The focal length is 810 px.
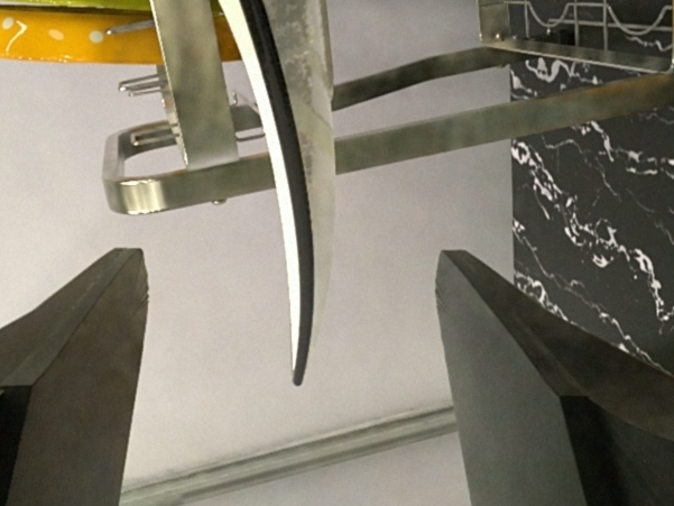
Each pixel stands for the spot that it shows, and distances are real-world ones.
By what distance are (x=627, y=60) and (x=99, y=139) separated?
0.510 metres

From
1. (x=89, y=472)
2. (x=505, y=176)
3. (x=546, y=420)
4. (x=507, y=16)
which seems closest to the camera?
(x=546, y=420)

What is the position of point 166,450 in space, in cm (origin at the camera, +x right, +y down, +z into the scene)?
(-21.2, 24.5, 99.3)

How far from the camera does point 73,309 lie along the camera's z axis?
11.1cm

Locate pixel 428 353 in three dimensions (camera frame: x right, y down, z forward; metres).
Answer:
(0.117, 0.129, 1.032)

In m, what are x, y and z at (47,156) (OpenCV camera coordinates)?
(-0.292, -0.097, 0.808)

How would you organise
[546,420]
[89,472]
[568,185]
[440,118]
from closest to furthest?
[546,420] → [89,472] → [440,118] → [568,185]

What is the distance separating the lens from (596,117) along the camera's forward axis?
49.2cm

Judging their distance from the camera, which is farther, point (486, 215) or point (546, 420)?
point (486, 215)

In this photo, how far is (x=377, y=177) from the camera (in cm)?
91.1

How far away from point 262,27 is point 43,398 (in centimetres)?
6.5

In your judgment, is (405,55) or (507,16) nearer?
(507,16)

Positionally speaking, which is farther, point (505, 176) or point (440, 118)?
point (505, 176)

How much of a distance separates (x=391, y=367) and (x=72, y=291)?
3.034 feet

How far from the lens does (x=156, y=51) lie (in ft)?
1.484

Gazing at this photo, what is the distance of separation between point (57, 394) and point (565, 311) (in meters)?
0.836

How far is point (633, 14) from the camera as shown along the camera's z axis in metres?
0.648

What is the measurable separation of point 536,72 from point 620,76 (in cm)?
15.1

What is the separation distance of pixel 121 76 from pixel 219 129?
0.401 metres

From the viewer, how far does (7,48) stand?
0.436 meters

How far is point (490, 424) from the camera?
0.115m

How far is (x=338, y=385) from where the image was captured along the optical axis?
1.017 metres

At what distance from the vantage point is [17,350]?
95 millimetres
